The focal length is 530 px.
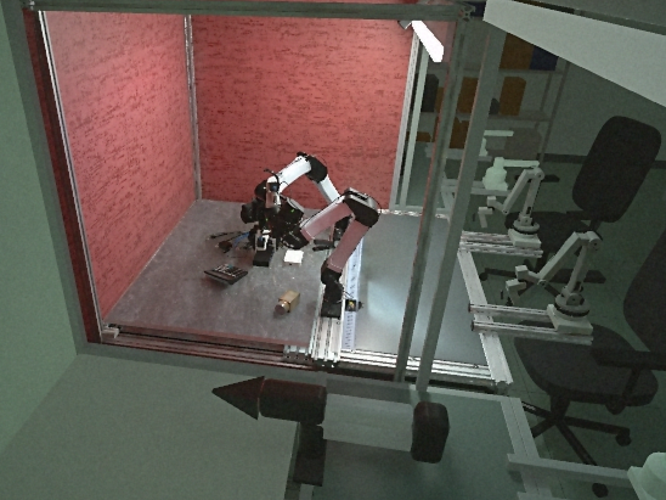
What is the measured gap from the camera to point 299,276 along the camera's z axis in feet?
6.76

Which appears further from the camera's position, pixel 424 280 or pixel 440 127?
pixel 424 280

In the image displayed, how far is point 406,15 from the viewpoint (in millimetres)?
1180

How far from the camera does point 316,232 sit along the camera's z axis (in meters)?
1.75

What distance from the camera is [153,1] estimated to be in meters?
1.19

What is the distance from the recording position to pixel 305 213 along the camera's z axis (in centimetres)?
261.8

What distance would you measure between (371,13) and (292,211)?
68.4 cm

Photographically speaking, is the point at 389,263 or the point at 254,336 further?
the point at 389,263

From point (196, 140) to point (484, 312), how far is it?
1.58 m

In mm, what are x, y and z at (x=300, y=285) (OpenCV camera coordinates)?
(-122, 134, 2004)

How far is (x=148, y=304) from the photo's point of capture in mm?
1803

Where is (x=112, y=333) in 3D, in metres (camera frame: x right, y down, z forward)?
(-0.733, 0.278, 1.669)

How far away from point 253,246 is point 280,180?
299 millimetres

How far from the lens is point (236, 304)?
6.070ft

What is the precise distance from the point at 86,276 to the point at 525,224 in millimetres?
1762

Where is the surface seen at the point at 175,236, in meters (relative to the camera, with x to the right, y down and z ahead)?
(-0.700, -0.062, 2.294)

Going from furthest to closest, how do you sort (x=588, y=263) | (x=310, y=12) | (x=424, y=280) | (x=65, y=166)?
1. (x=424, y=280)
2. (x=588, y=263)
3. (x=65, y=166)
4. (x=310, y=12)

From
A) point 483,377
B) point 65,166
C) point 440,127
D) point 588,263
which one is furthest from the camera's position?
point 588,263

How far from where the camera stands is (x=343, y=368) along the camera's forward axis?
5.375 feet

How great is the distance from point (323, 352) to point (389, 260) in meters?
0.68

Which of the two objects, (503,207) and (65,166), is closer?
(65,166)

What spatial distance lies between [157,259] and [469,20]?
1455mm

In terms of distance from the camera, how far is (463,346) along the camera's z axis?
1.74m
